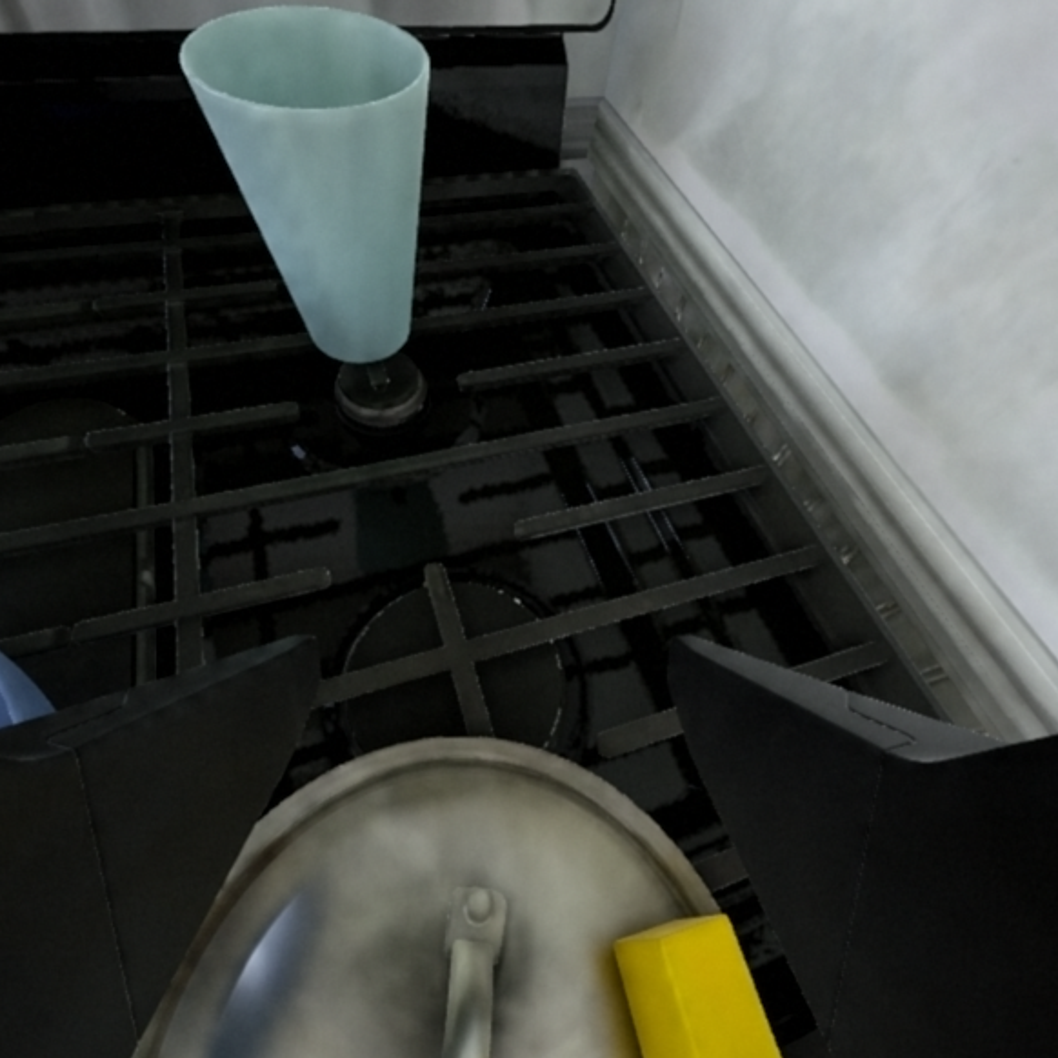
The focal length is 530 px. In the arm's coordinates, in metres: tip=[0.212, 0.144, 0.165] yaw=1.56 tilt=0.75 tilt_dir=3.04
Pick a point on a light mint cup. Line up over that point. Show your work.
Light mint cup: at (342, 177)
Going straight down, the gripper lands at: (476, 748)
Error right in the image ≈ -0.060 m
Error up in the image ≈ 0.189 m
Image right, in the arm's axes = (cos(yaw), sin(yaw)) = (cos(1.56), sin(1.56)) = (0.011, 1.000)
Image up, in the arm's axes = (-sin(yaw), cos(yaw)) = (-1.000, 0.011)
Move = error right × image right + error up × image up = -0.060 × (0.011, 1.000) + 0.189 × (-1.000, 0.011) = (-0.190, -0.058) m
Target = tip + move = (0.212, 0.144) + (-0.190, -0.058) = (0.022, 0.086) m
Length of the move = √((-0.190)² + (-0.058)²) = 0.199 m
Lined up to begin with (within 0.02 m)? 0.199 ≥ 0.02, so no
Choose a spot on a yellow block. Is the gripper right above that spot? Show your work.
Yellow block: at (717, 1044)
Going straight down, the gripper lands at: (476, 748)
Error right in the image ≈ 0.064 m
Error up in the image ≈ -0.076 m
Image right, in the arm's axes = (cos(yaw), sin(yaw)) = (cos(1.56), sin(1.56)) = (0.011, 1.000)
Image up, in the arm's axes = (-sin(yaw), cos(yaw)) = (-1.000, 0.011)
Move = error right × image right + error up × image up = 0.064 × (0.011, 1.000) + (-0.076) × (-1.000, 0.011) = (0.077, 0.063) m
Target = tip + move = (0.212, 0.144) + (0.077, 0.063) = (0.289, 0.207) m
Length of the move = √(0.077² + 0.063²) = 0.099 m
Lined up (within 0.02 m)? 0.099 ≥ 0.02, so no
